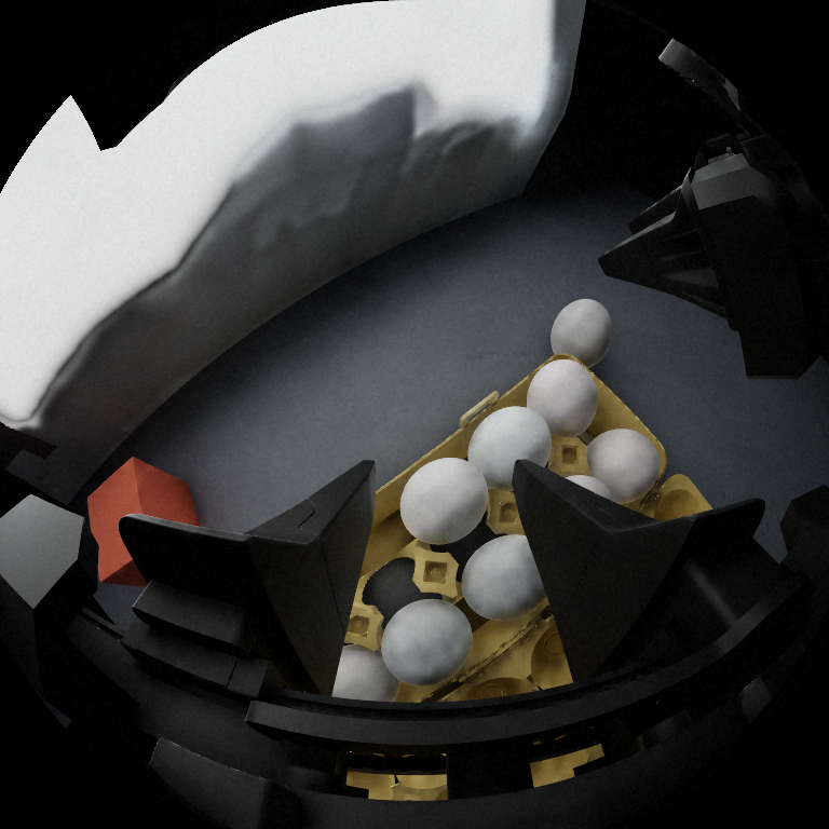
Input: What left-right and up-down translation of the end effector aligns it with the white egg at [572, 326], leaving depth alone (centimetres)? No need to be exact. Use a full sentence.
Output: The gripper is lined up with the white egg at [572, 326] once it moves 8 cm right and 5 cm up.
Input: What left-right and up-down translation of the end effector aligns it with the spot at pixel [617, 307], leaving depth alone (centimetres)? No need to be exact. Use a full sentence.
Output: The gripper is lined up with the spot at pixel [617, 307] once it moves 17 cm right and 6 cm up.
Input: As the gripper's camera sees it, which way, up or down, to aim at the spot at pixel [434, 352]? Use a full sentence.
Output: To line up on the spot at pixel [434, 352], the camera view shows the gripper should go up.
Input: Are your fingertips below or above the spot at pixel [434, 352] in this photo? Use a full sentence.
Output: The fingertips appear below the spot at pixel [434, 352] in the photo.
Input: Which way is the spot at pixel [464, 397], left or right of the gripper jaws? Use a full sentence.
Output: The spot at pixel [464, 397] lies to the gripper's right.
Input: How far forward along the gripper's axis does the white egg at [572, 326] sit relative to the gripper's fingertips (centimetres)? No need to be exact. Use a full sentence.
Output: Counting only the direction the gripper points, the white egg at [572, 326] is ahead of the jaw tips by 9 cm.
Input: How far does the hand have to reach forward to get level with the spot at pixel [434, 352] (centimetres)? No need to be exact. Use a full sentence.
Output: Only counting the approach direction, the spot at pixel [434, 352] is forward of the fingertip plane by 13 cm.
